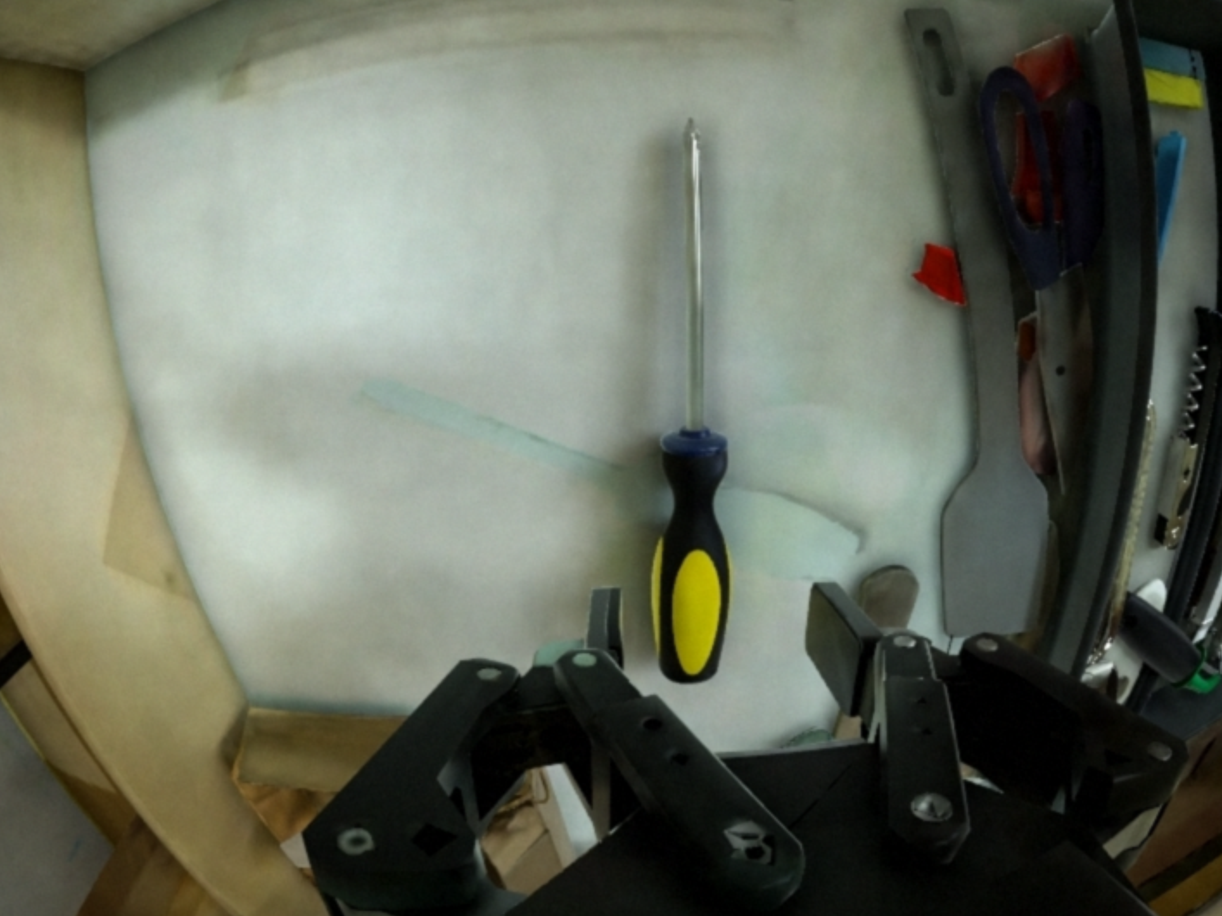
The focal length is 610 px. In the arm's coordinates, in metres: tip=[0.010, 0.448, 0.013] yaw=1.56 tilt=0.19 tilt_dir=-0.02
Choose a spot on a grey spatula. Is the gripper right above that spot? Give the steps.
Grey spatula: pixel (999, 602)
Where the gripper would land: (697, 546)
Gap right in the picture ≈ 0.147 m
Gap up in the picture ≈ -0.046 m
Picture right, in the arm's axes = (cos(yaw), sin(yaw)) = (cos(1.56), sin(1.56)) = (0.011, 1.000)
Picture up, in the arm's axes = (-sin(yaw), cos(yaw)) = (-1.000, 0.011)
Move = gap right * picture right + gap up * picture up = 0.147 * (0.011, 1.000) + (-0.046) * (-1.000, 0.011) = (0.048, 0.146) m
Target = tip + move = (0.010, 0.448) + (0.048, 0.146) = (0.058, 0.594) m
Length of the move = sqrt(0.048^2 + 0.146^2) = 0.154 m
Lined up (within 0.02 m)? 0.154 >= 0.02, so no
